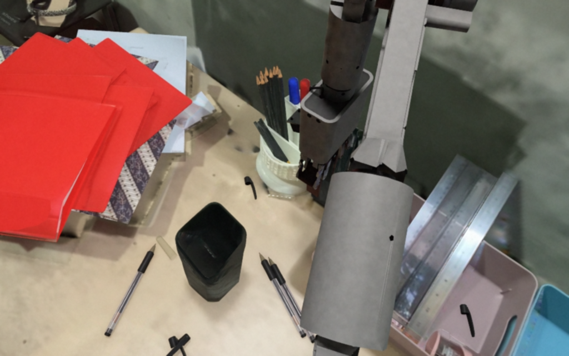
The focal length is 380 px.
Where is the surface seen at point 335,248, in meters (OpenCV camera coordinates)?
(0.029, 0.040, 0.216)

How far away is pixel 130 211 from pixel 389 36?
0.49 meters

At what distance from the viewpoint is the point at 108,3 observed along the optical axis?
1.03 meters

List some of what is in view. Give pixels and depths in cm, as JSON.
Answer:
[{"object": "ruler", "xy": [442, 213], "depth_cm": 63.9}, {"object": "black holder", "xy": [210, 263], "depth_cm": 52.0}, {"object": "red folder", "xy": [29, 62], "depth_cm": 73.4}]

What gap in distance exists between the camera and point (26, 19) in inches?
38.15

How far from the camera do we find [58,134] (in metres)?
0.61

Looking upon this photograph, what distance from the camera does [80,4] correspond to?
100.7 cm

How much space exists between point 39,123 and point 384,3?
0.60 meters

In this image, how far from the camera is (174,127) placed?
2.355ft

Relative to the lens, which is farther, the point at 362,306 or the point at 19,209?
the point at 19,209

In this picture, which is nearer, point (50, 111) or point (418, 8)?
point (418, 8)

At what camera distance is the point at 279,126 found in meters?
0.67

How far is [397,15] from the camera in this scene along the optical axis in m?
0.25

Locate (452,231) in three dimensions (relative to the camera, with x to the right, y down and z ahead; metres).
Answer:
(0.280, 0.089, 0.626)

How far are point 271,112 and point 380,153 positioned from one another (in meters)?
0.44

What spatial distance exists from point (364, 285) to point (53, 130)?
23.99 inches

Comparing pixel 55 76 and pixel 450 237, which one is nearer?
pixel 450 237

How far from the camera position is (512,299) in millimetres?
610
